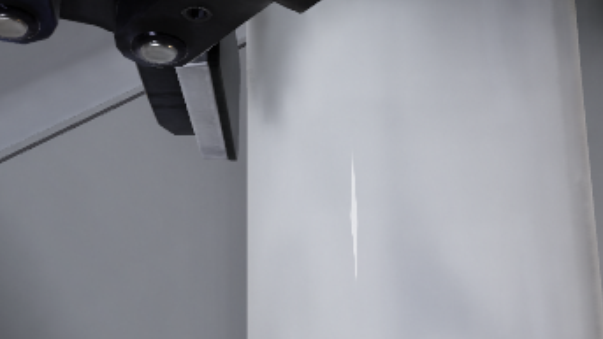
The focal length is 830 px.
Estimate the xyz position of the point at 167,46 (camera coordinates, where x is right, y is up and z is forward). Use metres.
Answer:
(-0.017, 0.016, 0.108)

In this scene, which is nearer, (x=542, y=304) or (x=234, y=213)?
(x=542, y=304)

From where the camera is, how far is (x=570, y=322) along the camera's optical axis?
164 mm

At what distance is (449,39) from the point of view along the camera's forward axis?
0.558 ft

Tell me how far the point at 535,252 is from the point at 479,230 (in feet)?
0.041

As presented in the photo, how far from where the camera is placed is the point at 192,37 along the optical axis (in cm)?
10.8

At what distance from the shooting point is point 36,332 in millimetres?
204

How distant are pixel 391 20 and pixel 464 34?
1.5cm

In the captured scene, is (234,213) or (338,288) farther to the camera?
(234,213)

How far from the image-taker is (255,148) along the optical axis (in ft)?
0.627

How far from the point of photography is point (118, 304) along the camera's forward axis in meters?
0.212

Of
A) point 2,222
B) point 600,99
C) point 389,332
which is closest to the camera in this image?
point 389,332

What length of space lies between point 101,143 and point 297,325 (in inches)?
3.33

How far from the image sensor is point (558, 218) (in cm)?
16.9

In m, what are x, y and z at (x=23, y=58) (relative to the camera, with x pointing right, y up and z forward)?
(-0.066, 0.026, 0.197)

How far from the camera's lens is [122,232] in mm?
217
